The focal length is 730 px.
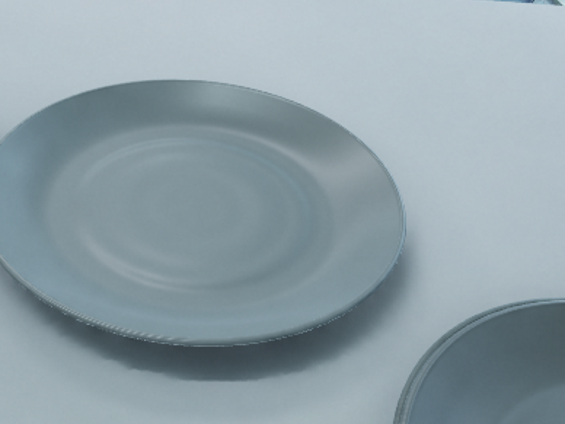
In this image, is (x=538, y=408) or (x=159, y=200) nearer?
(x=538, y=408)

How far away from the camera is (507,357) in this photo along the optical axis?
0.265 meters

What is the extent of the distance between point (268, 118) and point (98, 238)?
0.122 m

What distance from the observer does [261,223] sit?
1.046ft

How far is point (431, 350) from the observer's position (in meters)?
0.257

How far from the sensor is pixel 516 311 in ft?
0.901

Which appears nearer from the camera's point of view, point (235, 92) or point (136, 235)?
point (136, 235)

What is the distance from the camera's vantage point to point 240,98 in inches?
15.04

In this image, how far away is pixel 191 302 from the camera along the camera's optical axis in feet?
0.905

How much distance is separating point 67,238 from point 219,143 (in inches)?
3.98

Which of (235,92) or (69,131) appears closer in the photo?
(69,131)

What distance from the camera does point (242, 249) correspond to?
0.304 meters

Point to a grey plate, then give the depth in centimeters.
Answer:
[270,207], 32.9 centimeters

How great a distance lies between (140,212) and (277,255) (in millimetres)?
63

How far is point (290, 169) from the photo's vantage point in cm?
35.5

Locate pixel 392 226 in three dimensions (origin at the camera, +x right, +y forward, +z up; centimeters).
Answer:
(4.6, 31.2, -0.6)

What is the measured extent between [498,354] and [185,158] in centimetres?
16.7

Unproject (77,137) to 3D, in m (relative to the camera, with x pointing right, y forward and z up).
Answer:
(-0.099, 0.345, 0.036)
